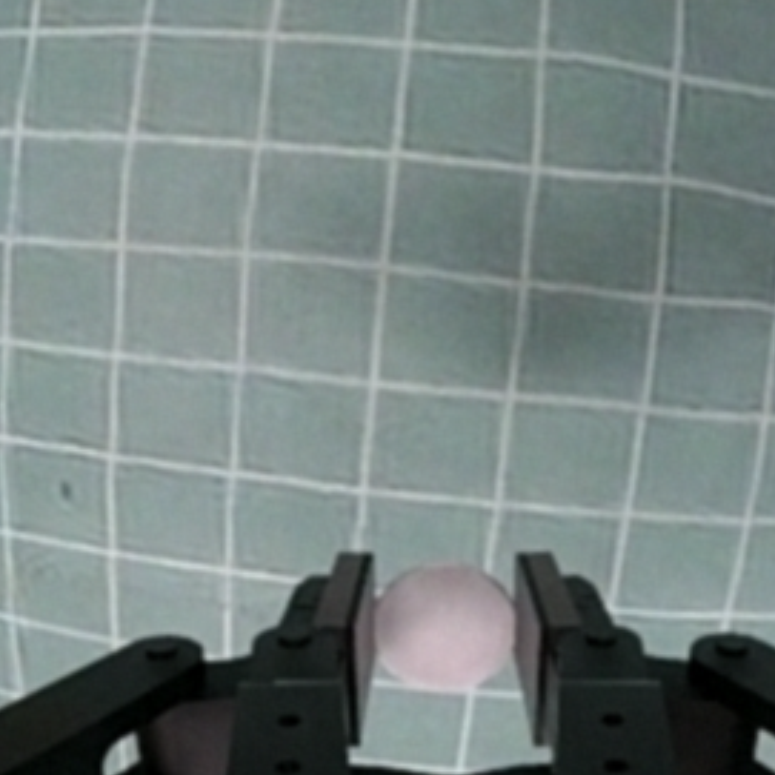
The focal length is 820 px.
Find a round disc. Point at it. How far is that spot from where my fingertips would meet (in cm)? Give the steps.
Where the fingertips would meet: at (444, 612), depth ≈ 14.9 cm
Round disc: at (470, 622), depth ≈ 15.1 cm
Ahead = object depth − fingertip depth = 15.1 − 14.9 = 0.2 cm
Right of the fingertips ≈ 0.5 cm
Down from the fingertips ≈ 0.2 cm
Distance = √(ahead² + right² + down²) = √(0.2² + 0.5² + 0.2²) = 0.6 cm
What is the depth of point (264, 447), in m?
0.285
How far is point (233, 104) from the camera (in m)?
0.272
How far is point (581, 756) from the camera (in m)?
0.073
